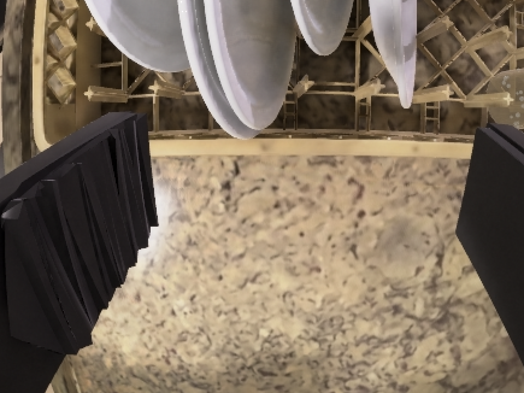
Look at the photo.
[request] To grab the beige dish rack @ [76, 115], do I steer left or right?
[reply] From what I can see, left.
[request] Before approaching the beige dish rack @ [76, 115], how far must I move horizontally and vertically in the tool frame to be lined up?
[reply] It's 21.7 cm left and 3.6 cm down.
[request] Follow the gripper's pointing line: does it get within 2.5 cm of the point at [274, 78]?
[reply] no
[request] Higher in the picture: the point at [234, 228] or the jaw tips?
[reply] In the picture, the jaw tips appear higher than the point at [234, 228].
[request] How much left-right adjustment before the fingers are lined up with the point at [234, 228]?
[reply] Roughly 8.1 cm left for the point at [234, 228].
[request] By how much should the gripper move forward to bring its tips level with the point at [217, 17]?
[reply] Around 10.5 cm forward.
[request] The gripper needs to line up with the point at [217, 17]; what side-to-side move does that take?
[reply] That's 4.4 cm left.
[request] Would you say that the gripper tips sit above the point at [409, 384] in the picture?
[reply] Yes.
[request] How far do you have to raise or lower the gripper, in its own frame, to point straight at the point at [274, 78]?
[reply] It's 1.6 cm down.
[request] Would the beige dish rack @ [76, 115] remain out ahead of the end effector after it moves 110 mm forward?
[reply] yes
